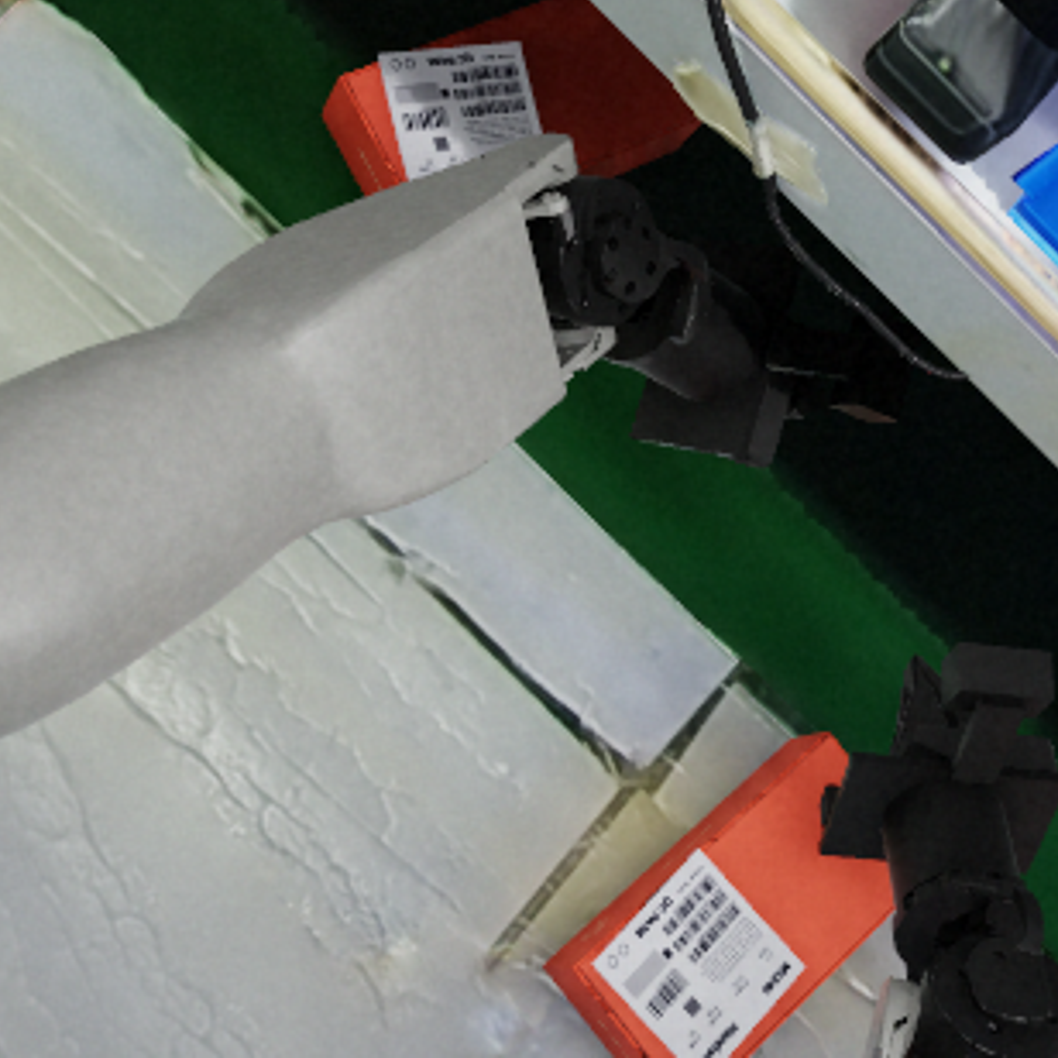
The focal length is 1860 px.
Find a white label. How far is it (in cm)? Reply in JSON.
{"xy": [695, 1004], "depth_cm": 88.5}
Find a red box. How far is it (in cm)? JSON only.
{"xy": [589, 1011], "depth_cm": 89.9}
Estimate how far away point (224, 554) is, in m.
0.629
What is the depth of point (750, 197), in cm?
106.3
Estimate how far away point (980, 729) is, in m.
0.802
